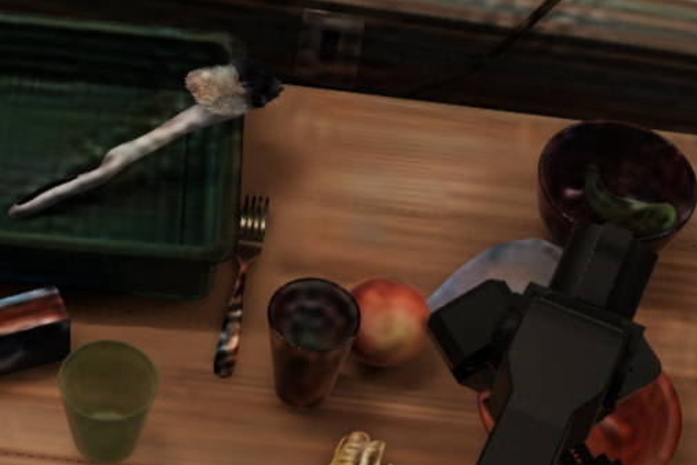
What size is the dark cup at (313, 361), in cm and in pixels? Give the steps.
Real span ≈ 11.2 cm
Edge pixels: (313, 277), (313, 407)
Span in pixels = 407 − 277 = 130 px
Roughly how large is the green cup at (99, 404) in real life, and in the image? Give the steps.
Real span ≈ 10.0 cm
Edge pixels: (83, 456), (121, 340)
Span in pixels = √((121 − 83)² + (456 − 340)²) = 122 px
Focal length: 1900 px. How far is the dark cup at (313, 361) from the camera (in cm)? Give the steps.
Distance = focal length × real span / span in pixels = 1900 × 11.2 / 130 = 163.7 cm
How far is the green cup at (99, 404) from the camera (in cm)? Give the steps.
Distance = focal length × real span / span in pixels = 1900 × 10.0 / 122 = 155.7 cm
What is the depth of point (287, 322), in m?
1.56
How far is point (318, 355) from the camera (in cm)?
149.9
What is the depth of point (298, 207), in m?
1.72
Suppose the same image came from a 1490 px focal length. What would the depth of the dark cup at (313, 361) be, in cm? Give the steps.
Distance = focal length × real span / span in pixels = 1490 × 11.2 / 130 = 128.4 cm
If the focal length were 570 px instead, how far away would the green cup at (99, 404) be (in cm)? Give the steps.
Distance = focal length × real span / span in pixels = 570 × 10.0 / 122 = 46.7 cm
